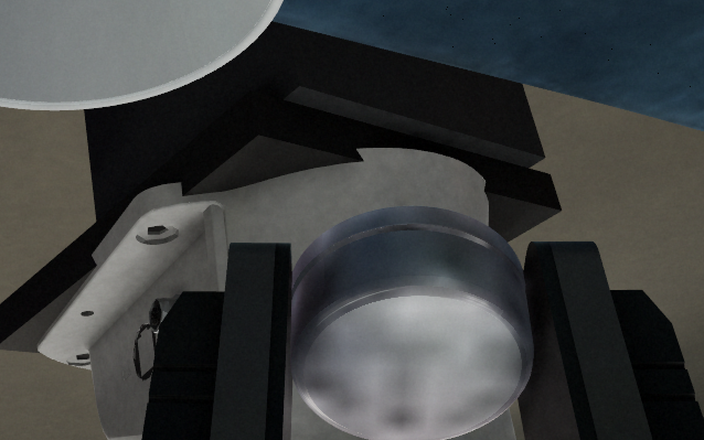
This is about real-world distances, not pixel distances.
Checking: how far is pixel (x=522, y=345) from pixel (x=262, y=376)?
The vector from pixel (x=522, y=345) to pixel (x=262, y=376) has a length of 1.2 inches.

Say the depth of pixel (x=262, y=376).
The distance between the lens and pixel (x=262, y=376) is 4.4 inches.

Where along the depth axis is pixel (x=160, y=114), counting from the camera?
Pixel (x=160, y=114) appears at a camera distance of 19.2 inches.

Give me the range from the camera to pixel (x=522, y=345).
The camera is separated from pixel (x=522, y=345) by 5.0 inches.

